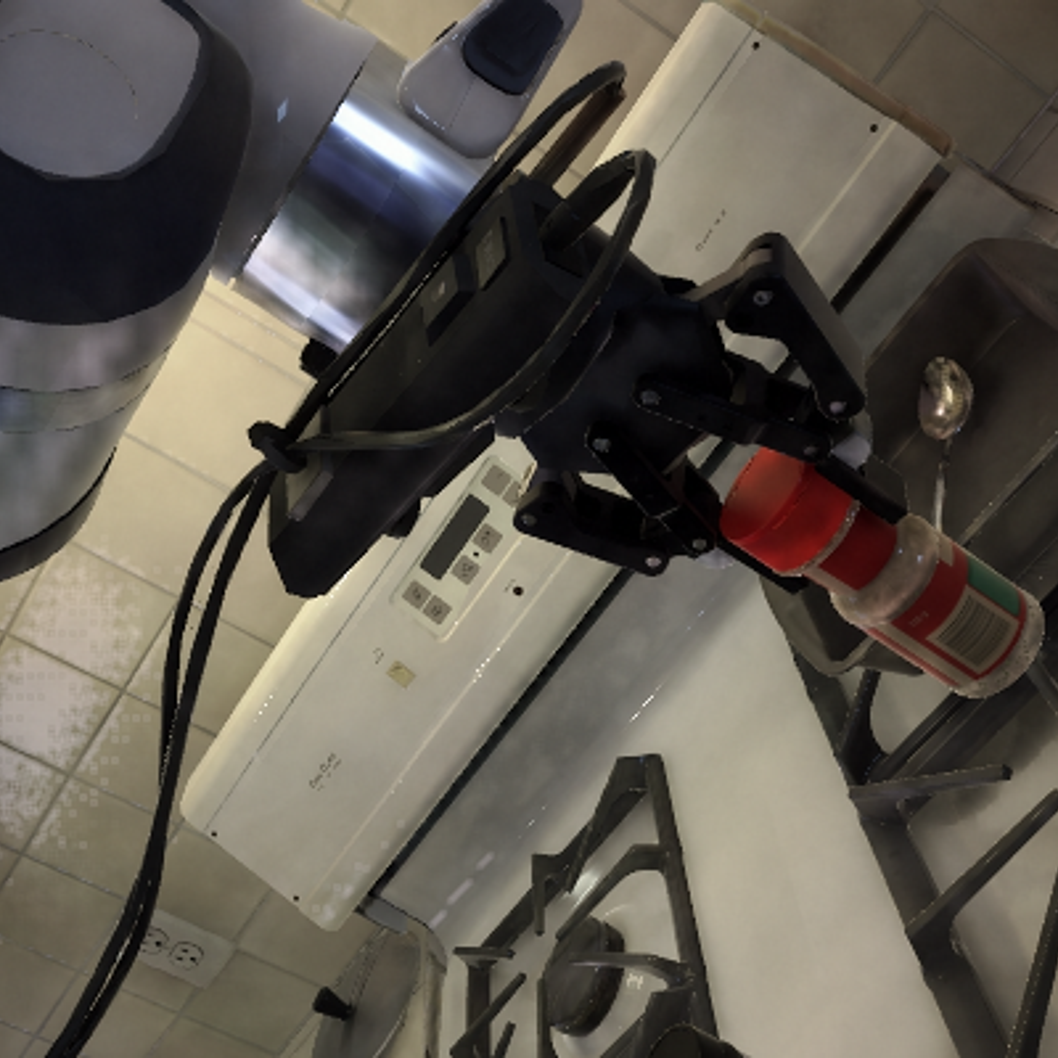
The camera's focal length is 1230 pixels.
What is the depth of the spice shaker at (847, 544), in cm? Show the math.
Actual size ≈ 12.2 cm
Edges: (740, 473), (1028, 665)
Size in pixels = √((1028 - 740)² + (665 - 473)²) = 346 px
Distance = focal length · actual size / size in pixels = 1230 · 12.2 / 346 = 43.4 cm
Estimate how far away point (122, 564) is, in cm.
102.6
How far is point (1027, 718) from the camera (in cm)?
64.4
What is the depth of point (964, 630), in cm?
42.8
